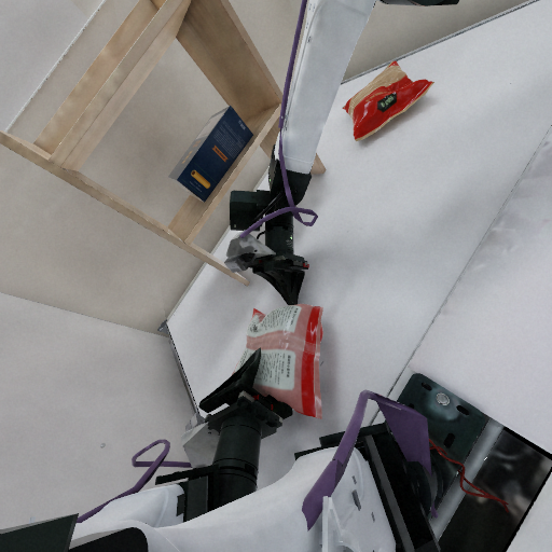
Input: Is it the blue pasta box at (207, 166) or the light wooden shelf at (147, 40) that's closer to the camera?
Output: The light wooden shelf
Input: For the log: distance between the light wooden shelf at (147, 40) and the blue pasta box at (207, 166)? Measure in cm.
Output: 18.9 centimeters
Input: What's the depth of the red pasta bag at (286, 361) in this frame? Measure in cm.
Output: 30.9 centimeters
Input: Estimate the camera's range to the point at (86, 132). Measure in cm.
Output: 31.9 centimeters
